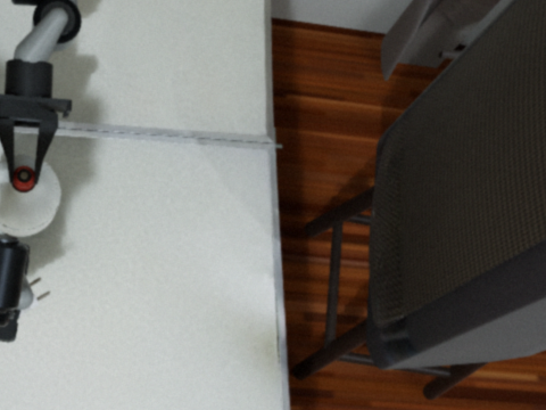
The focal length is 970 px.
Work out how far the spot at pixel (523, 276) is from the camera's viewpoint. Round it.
The estimated depth of the spot at pixel (523, 276) from the camera is 1.2 m.

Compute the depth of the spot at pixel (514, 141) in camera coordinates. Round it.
The camera is separated from the spot at pixel (514, 141) by 1.2 m.

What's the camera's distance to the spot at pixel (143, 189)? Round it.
The camera sees the spot at pixel (143, 189) at a depth of 1.4 m.

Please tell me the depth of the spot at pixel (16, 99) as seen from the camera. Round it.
The range from the camera to the spot at pixel (16, 99) is 1.1 m.

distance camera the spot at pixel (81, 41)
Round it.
From where the picture was taken, the spot at pixel (81, 41) is about 1.4 m away.

